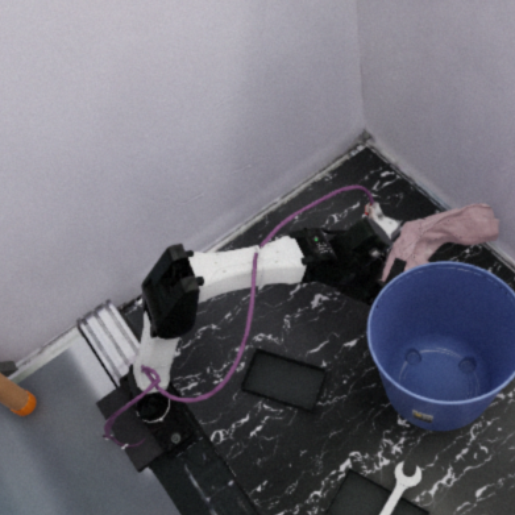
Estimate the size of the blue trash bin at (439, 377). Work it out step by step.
True size: about 26.5 cm
Opposite edges: (387, 395), (502, 280)
Size in pixels = sqrt((502 - 387)^2 + (395 - 280)^2) = 163 px
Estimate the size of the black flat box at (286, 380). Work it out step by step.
True size: about 16.2 cm
Opposite edges: (247, 368), (321, 391)
Size in pixels = sqrt((321 - 247)^2 + (391 - 368)^2) = 77 px
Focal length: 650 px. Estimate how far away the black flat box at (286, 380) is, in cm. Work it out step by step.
Depth = focal length * true size / size in pixels = 650 * 16.2 / 77 = 136.8 cm
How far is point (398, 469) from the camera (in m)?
1.18
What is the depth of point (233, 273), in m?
0.99
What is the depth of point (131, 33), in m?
1.08
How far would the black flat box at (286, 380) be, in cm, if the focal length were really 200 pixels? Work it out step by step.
Depth = focal length * true size / size in pixels = 200 * 16.2 / 77 = 42.1 cm
